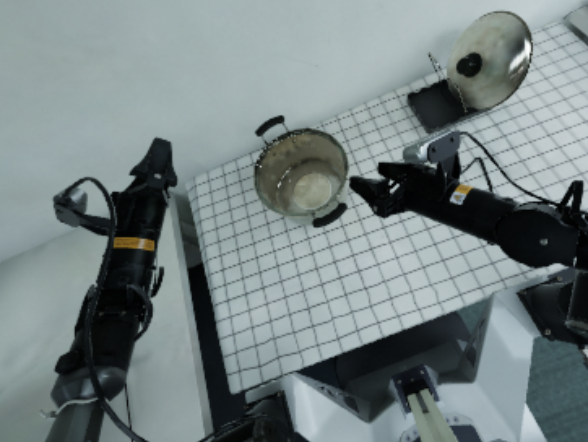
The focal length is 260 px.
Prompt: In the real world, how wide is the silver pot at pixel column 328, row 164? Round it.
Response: To fit around the silver pot at pixel column 328, row 164, the fingers should spread 0.25 meters.

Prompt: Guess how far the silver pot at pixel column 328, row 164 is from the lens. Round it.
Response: Relative to the camera, the silver pot at pixel column 328, row 164 sits at a depth of 0.74 meters.

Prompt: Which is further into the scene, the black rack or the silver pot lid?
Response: Of the black rack and the silver pot lid, the one farther from the camera is the black rack.

